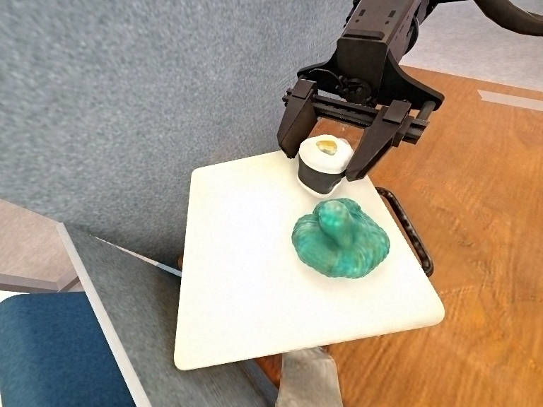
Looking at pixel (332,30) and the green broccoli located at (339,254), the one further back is pixel (332,30).
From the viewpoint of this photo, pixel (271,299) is 11.8 centimetres away.
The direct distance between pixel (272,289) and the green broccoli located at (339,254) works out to 4.9 centimetres.
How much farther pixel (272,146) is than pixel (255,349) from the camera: 19.6 centimetres.
